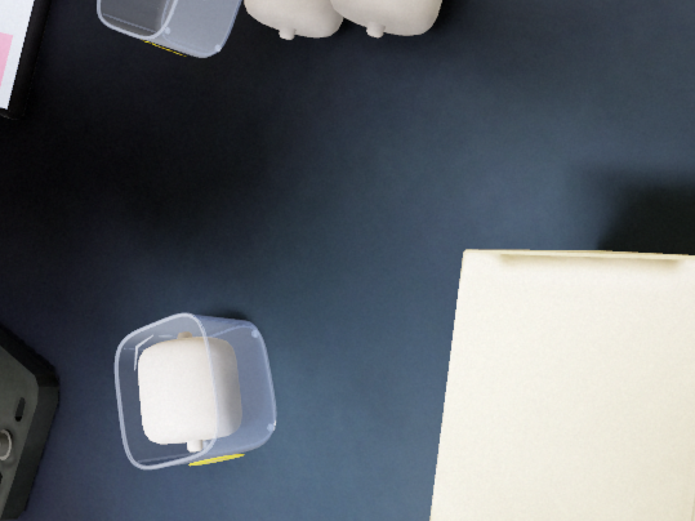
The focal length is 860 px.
How far back from the lens is the point at 34,156? 39.0 cm
How far back from the lens is the point at 552,246? 23.6 cm
How far back from the lens is the point at 663,76? 22.3 cm
How far back from the lens is the point at 27,138? 39.5 cm
How far back from the lens is the point at 62,130? 37.8 cm
